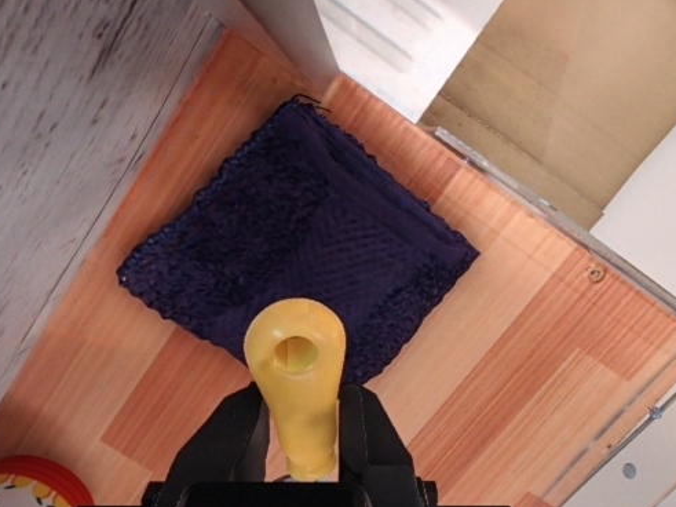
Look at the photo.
Q: distance between point (353, 126) and the dark towel at (282, 182)? Roughly is fine.
4 centimetres
Which is nearer to the camera, would you say: the dark towel at (282, 182) or the knife at (302, 400)?
The knife
Point (394, 353) from point (606, 21), distance? Roughly is fine.
23 centimetres
What's the depth to point (361, 375)? Roughly is fine.
19 centimetres
Point (606, 21) closer than 50 centimetres to the lens? Yes or no?
Yes
From where this photo was taken, how far away is point (326, 425)? Roughly is fine.
13 centimetres
I want to know how far point (353, 126) is from the camera. Roughly is fine.
17 centimetres
How far is point (394, 353) from me, looking through this camera? Roughly is fine.
19 centimetres
